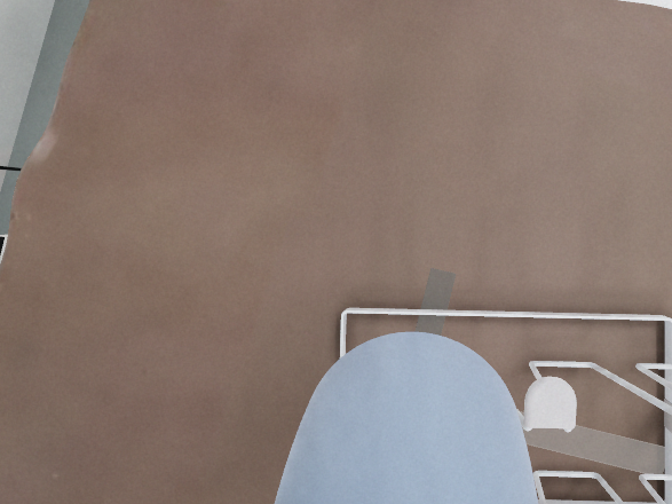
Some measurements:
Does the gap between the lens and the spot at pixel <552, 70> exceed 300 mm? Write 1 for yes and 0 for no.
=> 1
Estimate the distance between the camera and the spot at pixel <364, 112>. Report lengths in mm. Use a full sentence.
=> The spot at pixel <364, 112> is at a depth of 428 mm.
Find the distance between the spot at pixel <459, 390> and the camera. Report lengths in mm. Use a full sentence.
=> From where the picture was taken, the spot at pixel <459, 390> is about 167 mm away.
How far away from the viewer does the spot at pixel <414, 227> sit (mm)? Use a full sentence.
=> The estimated depth of the spot at pixel <414, 227> from the camera is 426 mm.
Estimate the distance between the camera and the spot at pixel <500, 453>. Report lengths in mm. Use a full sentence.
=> The range from the camera to the spot at pixel <500, 453> is 146 mm.
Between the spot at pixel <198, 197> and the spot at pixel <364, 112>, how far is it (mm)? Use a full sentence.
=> A straight line from the spot at pixel <364, 112> to the spot at pixel <198, 197> would be 134 mm long.
